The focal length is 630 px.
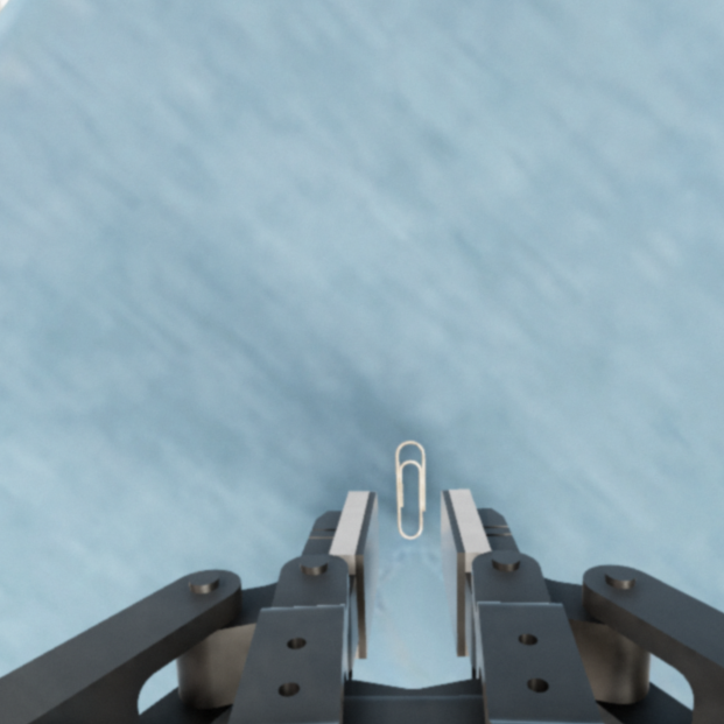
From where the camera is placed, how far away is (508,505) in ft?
0.555

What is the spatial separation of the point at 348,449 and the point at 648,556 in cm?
8.8

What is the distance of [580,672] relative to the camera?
0.073 m

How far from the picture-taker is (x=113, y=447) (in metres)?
0.174

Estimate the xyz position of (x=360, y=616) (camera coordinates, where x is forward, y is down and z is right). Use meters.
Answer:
(0.120, 0.049, 0.000)

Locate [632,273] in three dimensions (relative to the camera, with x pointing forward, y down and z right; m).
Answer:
(0.158, -0.022, 0.068)

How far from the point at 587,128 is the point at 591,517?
10.0cm

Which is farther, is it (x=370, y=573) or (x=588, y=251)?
(x=588, y=251)

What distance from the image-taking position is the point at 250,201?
0.529 feet

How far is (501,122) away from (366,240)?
43 millimetres

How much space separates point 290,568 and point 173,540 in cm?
7.7

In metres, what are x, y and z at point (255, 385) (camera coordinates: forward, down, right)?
(0.169, 0.006, -0.028)

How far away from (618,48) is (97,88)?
12.5 cm

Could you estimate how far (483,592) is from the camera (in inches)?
3.97

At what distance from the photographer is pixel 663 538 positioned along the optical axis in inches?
6.61

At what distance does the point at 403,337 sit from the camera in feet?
0.538

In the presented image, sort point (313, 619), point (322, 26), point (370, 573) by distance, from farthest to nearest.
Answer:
point (322, 26) → point (370, 573) → point (313, 619)

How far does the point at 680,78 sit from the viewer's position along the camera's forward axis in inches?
5.90

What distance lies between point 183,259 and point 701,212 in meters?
0.130

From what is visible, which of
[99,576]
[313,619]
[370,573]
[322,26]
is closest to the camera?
[313,619]

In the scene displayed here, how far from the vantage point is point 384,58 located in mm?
154

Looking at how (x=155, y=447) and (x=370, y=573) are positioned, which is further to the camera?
(x=155, y=447)

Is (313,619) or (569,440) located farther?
(569,440)
